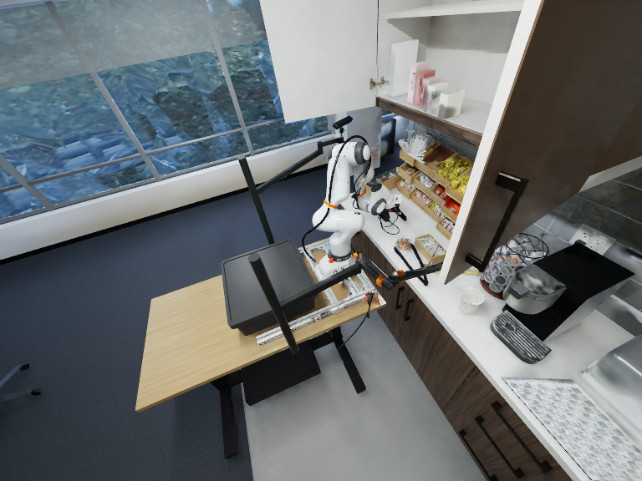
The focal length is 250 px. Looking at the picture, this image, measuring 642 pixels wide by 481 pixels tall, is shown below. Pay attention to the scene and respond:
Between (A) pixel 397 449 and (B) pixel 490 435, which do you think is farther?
(A) pixel 397 449

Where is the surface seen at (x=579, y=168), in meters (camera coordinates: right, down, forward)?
(0.638, -0.178, 0.616)

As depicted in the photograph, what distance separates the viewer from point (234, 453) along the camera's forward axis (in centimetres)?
145.2

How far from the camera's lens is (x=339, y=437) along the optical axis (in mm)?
1559

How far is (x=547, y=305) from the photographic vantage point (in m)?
0.876

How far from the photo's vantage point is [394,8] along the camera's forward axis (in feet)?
4.233

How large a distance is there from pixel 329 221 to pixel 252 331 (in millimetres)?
640

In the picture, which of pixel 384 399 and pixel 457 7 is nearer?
pixel 457 7

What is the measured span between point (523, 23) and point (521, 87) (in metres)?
0.065

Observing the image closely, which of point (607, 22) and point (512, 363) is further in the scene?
point (512, 363)

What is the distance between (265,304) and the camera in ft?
3.745

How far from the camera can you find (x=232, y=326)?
1.074m

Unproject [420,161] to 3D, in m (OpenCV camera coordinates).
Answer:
(0.622, -0.496, 1.569)

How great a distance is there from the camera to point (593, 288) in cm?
81.1

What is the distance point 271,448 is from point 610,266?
1.915 m

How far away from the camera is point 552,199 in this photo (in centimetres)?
63.9

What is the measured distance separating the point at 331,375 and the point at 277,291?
1.021 meters
